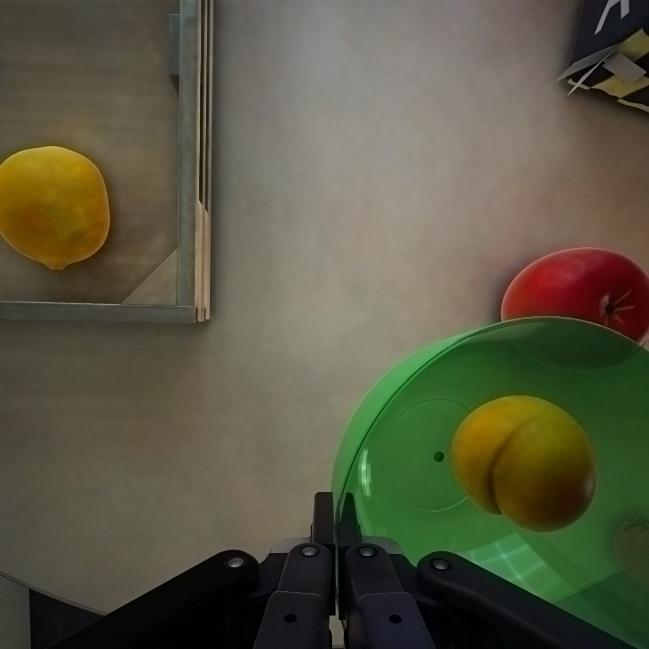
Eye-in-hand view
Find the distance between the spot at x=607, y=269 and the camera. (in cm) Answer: Roughly 22.6 centimeters
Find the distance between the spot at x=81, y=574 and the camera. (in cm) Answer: Roughly 26.8 centimeters
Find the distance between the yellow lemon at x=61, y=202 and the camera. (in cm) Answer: Roughly 20.4 centimeters
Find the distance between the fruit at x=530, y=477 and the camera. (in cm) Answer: Roughly 17.2 centimeters
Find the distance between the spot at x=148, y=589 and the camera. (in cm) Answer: Roughly 27.3 centimeters
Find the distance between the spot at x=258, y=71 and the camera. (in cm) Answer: Roughly 26.8 centimeters
